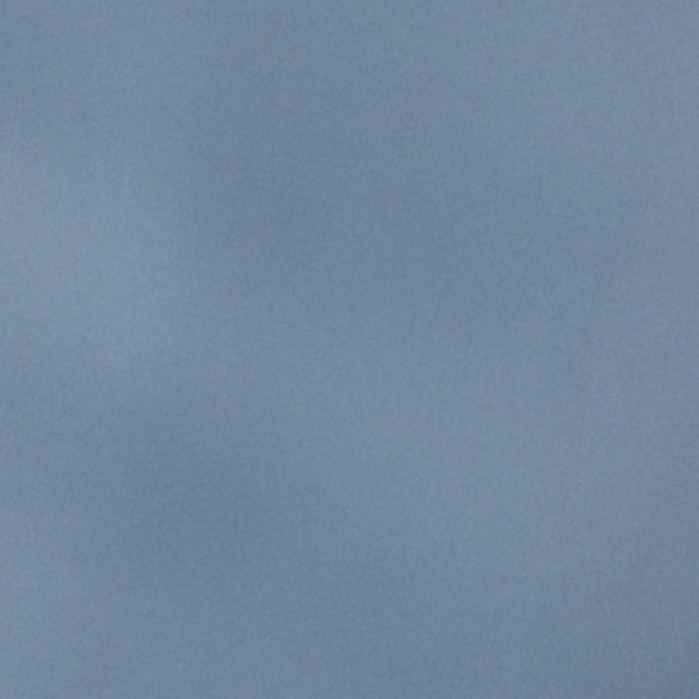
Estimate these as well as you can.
- is pixel 148,12 closer than 20 centimeters to the camera
= Yes
- Give the depth of pixel 478,97 relative to the camera. (Unit: centimetres)
= 9.8
- Depth to pixel 79,554, please. (Unit: centimetres)
= 9.6
- So how far is pixel 148,12 from pixel 562,213 (centimetres)?
= 2.4
